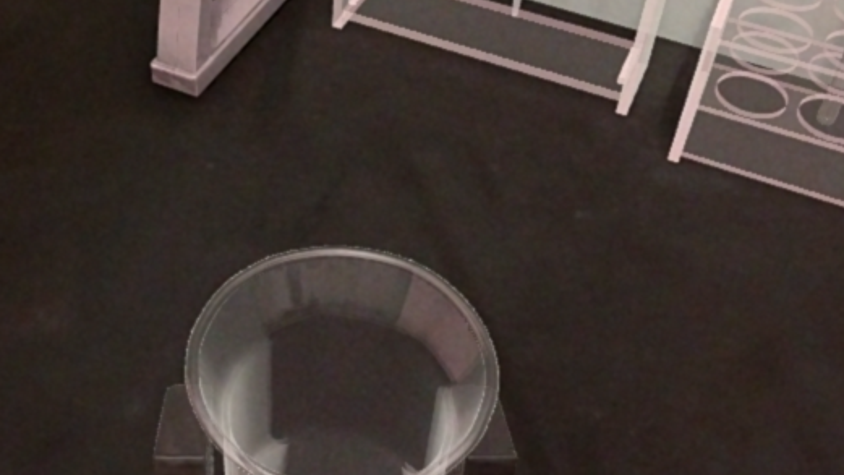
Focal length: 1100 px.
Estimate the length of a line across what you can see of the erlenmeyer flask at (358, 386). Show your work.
Actual span ~ 4.4 cm
Edges: (186, 386), (498, 386)
Apparent span = 498 - 186 = 312 px
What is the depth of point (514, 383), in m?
0.405
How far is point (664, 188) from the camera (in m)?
0.488
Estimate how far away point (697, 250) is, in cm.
46.0
